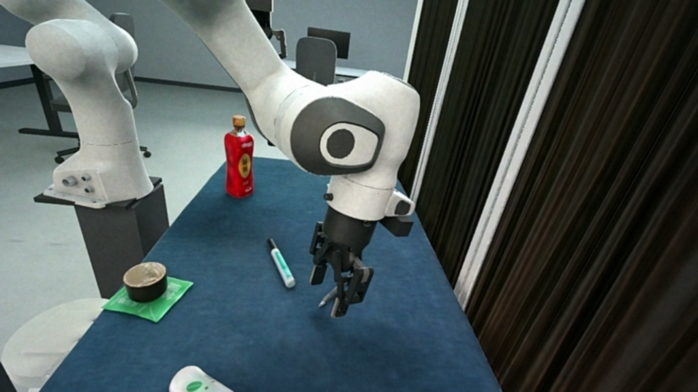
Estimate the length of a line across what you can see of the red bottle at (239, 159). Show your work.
Physical span ~ 18.7 cm
Edges: (239, 128), (239, 198)
Span in the image = 198 - 128 = 70 px
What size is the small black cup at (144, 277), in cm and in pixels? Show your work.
Physical span ~ 6.8 cm
Edges: (140, 264), (153, 301)
Span in the image = sqrt((153 - 140)**2 + (301 - 264)**2) = 39 px
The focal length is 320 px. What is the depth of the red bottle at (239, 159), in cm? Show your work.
Distance from the camera = focal length * physical span / span in the image = 320 * 18.7 / 70 = 85.5 cm
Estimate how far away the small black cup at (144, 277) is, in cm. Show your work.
Distance from the camera = focal length * physical span / span in the image = 320 * 6.8 / 39 = 55.8 cm
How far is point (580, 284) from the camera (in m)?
0.586
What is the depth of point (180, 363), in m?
0.439
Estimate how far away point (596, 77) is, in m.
0.572
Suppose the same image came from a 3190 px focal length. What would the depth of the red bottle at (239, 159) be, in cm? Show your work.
Distance from the camera = focal length * physical span / span in the image = 3190 * 18.7 / 70 = 852.2 cm
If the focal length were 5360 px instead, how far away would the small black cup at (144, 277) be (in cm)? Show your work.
Distance from the camera = focal length * physical span / span in the image = 5360 * 6.8 / 39 = 934.6 cm
